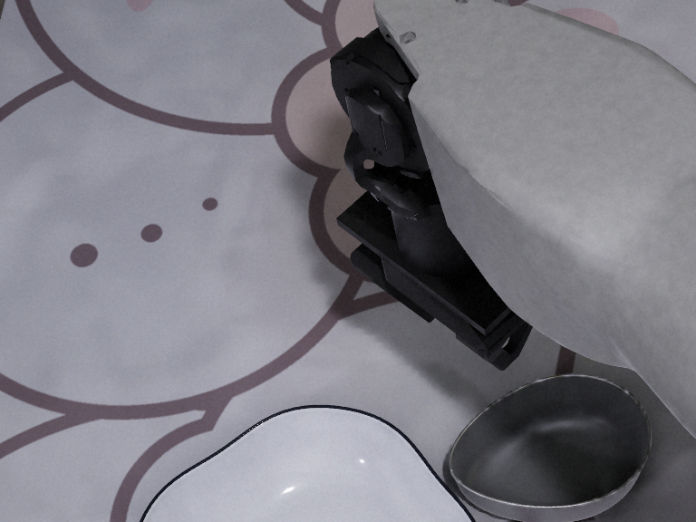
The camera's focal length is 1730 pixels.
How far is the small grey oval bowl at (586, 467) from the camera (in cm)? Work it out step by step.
Physical size ≈ 11.4 cm
Edge pixels: (451, 447), (650, 447)
Apparent size = 650 - 451 = 199 px
Distance from the camera = focal length × physical size / apparent size = 1730 × 11.4 / 199 = 99.1 cm
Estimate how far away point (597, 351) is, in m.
0.673
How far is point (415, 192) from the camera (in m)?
0.794
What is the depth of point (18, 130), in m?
1.198
